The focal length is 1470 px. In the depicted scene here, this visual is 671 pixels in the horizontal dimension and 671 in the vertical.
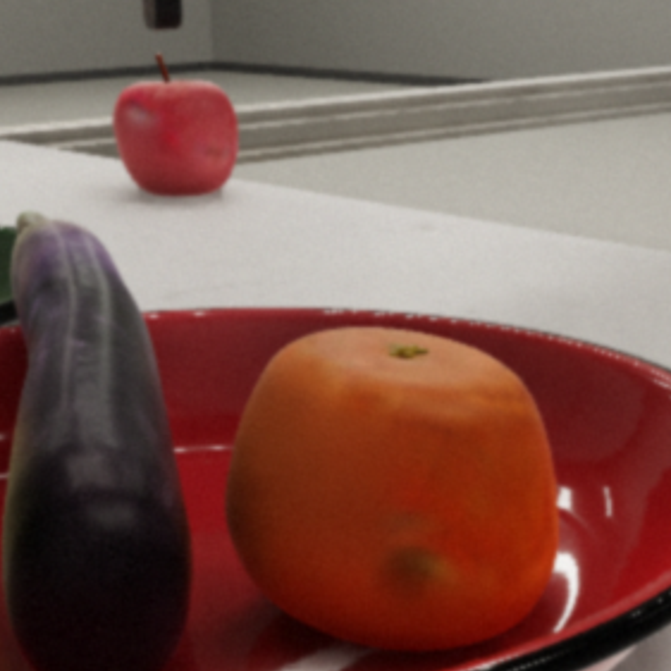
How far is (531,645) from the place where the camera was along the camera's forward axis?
20.4 centimetres

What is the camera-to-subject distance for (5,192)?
906 mm

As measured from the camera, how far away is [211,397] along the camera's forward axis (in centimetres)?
40.5

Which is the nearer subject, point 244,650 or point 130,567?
point 130,567

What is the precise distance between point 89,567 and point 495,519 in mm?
72

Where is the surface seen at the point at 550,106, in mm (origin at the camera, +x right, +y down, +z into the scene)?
(290, -308, 1993)

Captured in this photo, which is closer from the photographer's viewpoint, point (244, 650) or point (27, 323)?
point (244, 650)

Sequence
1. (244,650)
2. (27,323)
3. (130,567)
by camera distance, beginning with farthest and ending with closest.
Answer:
1. (27,323)
2. (244,650)
3. (130,567)

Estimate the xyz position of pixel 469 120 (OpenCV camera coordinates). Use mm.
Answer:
(173, -276, 1910)

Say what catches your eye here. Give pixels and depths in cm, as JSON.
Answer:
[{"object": "red apple", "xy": [185, 125], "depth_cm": 83.8}, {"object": "purple eggplant", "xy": [125, 552], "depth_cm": 24.6}, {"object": "orange fruit", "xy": [378, 507], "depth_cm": 25.7}]

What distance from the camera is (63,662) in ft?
0.812

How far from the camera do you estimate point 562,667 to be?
20.1cm

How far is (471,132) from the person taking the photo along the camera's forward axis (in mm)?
1916

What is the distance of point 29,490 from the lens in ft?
0.833

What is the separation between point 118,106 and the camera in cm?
86.3

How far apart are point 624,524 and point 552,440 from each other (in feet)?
0.159

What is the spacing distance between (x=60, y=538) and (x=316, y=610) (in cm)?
5.0

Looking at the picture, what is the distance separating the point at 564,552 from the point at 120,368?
0.101 metres
